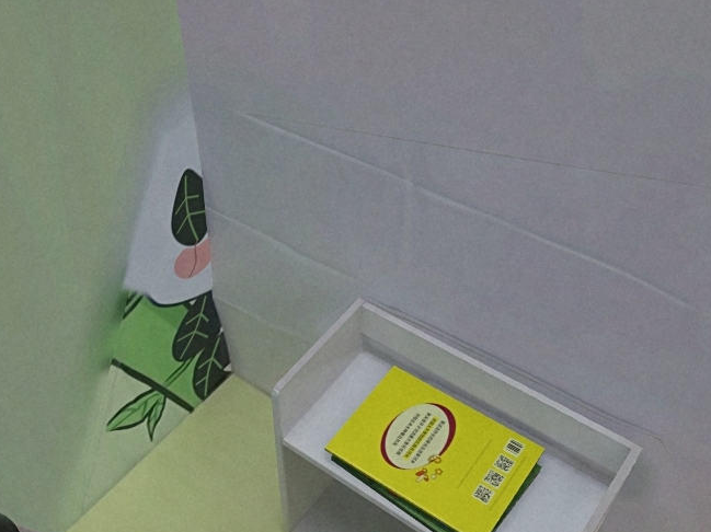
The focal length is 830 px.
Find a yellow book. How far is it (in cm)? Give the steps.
Position in the image: (416, 450)
Endpoints: (362, 404), (512, 498)
Span in pixels = sqrt((512 - 362)**2 + (498 - 404)**2) = 177 px
Real span ~ 22.2 cm
Depth = focal length * real span / span in pixels = 830 * 22.2 / 177 = 104.1 cm
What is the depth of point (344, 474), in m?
1.06
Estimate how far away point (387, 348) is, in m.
1.13
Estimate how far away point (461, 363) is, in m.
1.05
